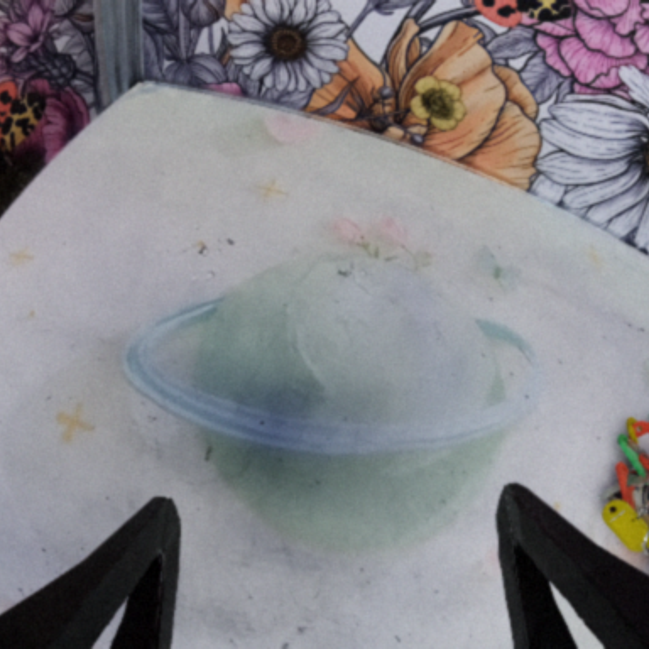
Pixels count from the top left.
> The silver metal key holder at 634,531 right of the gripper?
Yes.
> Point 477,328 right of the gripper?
Yes.
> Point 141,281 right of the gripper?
No.
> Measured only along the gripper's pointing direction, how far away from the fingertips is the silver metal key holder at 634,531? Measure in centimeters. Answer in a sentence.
The gripper's remaining advance to be level with the silver metal key holder at 634,531 is 5.1 cm.
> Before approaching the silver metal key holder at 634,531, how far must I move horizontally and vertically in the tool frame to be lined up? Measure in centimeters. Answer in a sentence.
The alignment correction needed for the silver metal key holder at 634,531 in the end effector's frame is 20.3 cm right and 13.4 cm down.
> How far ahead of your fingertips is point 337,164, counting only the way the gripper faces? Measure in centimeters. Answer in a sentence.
The approach-axis offset between the TCP and point 337,164 is 30.3 cm.
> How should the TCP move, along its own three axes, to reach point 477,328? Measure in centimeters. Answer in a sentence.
The TCP reaches point 477,328 after a tool-frame translation of 10.3 cm right, 4.4 cm down and 18.4 cm forward.
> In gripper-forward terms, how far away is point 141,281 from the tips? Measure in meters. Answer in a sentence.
Looking down the gripper's axis, the fingertips are behind point 141,281 by 0.168 m.
